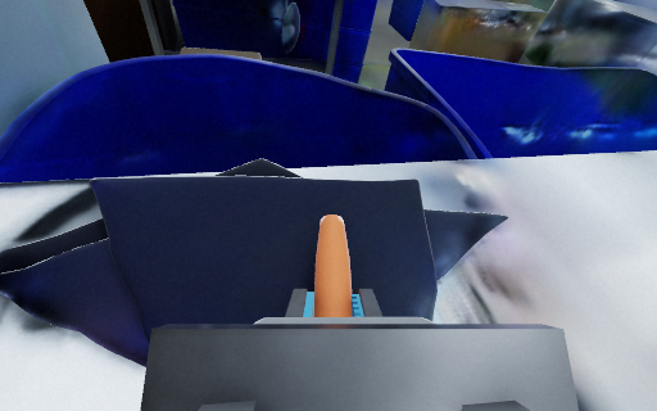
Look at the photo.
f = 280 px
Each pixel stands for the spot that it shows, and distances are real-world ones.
Distance (the point at (119,126), the point at (438,75)) = 0.925 m
farthest of the dark fabric seen at (35,256) and the point at (119,126) = The point at (119,126)
range the point at (581,285) to the dark fabric seen at (35,256) = 0.341 m
depth margin the point at (447,130) over the point at (585,238) = 0.216 m
